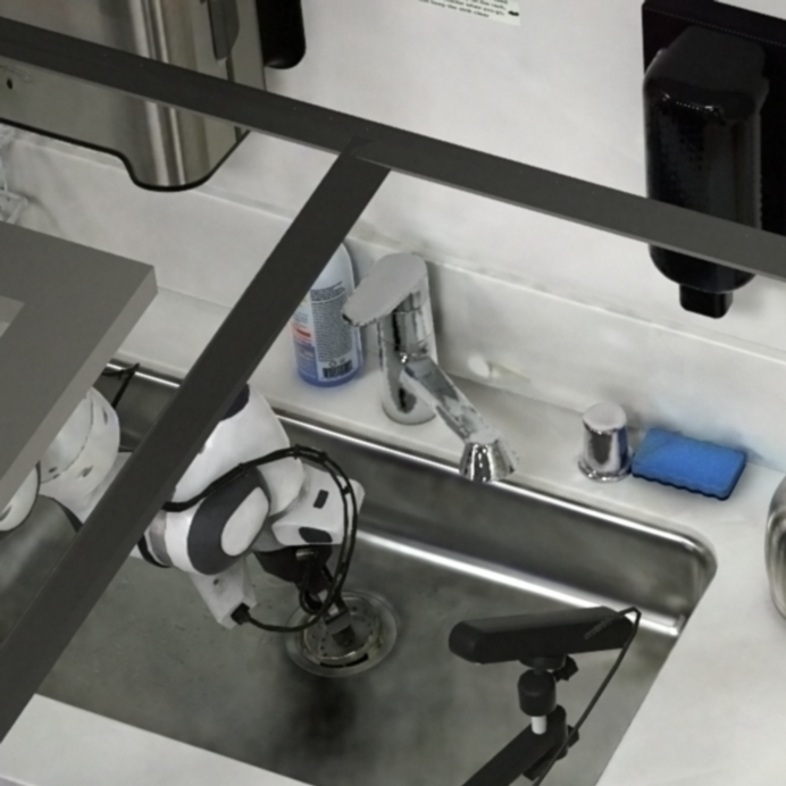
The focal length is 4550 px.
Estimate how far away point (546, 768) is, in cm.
365.5
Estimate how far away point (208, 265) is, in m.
4.551
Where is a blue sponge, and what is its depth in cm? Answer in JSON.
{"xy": [662, 461], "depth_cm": 439.7}
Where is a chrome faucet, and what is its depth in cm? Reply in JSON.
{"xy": [401, 386], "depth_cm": 443.0}
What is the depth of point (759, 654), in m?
4.251
